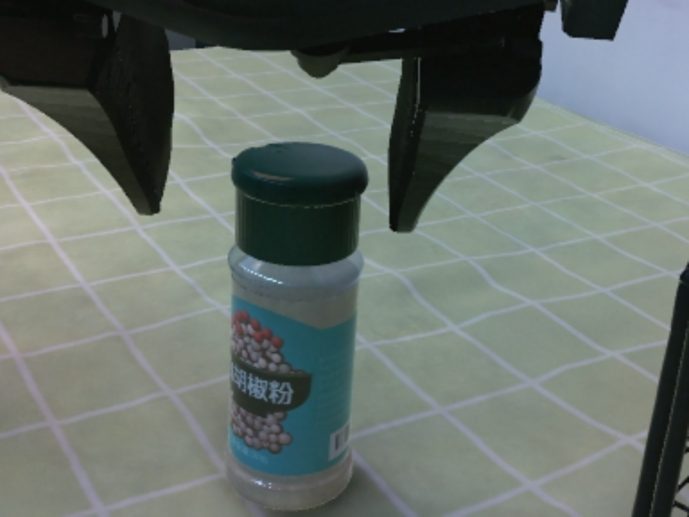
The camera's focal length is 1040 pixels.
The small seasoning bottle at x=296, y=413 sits 286 mm from the camera.
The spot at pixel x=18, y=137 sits 591 mm from the camera.
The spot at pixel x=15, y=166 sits 546 mm from the camera.
